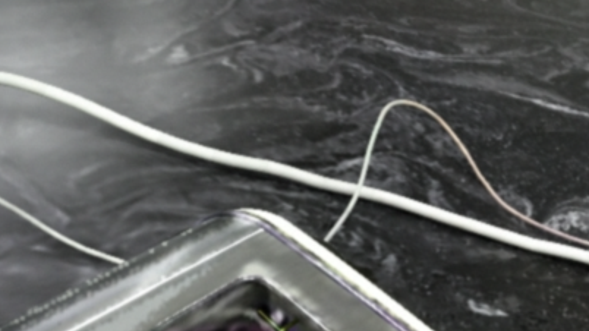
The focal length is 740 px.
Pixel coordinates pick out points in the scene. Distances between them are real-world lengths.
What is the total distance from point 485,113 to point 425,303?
0.226m

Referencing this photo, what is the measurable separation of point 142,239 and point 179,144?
0.077m

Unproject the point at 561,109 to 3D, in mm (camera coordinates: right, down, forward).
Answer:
(227, -49, 617)

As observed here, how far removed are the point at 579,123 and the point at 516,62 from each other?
97mm

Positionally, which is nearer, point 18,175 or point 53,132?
point 18,175

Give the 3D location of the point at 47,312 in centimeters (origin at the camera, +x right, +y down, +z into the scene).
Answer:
(-5.6, 3.4, 17.7)

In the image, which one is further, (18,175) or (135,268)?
(18,175)

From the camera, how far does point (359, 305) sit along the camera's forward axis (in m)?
0.179

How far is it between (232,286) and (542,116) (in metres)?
0.483

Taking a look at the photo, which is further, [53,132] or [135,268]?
[53,132]

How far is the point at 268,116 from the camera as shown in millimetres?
545

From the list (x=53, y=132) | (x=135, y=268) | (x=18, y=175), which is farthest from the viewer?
(x=53, y=132)

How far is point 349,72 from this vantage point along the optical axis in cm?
61.0

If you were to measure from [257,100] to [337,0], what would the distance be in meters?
0.198

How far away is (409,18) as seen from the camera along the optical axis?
2.316 ft

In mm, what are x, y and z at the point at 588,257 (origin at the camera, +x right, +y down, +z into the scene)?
(187, 58, 455)

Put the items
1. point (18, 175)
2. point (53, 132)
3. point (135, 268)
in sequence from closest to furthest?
point (135, 268)
point (18, 175)
point (53, 132)

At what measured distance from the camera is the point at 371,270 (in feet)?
1.429

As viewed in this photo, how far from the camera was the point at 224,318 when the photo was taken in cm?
18.7

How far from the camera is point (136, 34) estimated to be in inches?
23.86

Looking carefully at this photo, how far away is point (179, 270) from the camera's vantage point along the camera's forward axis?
0.611ft

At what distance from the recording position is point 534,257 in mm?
464

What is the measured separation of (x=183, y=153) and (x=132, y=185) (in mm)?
40
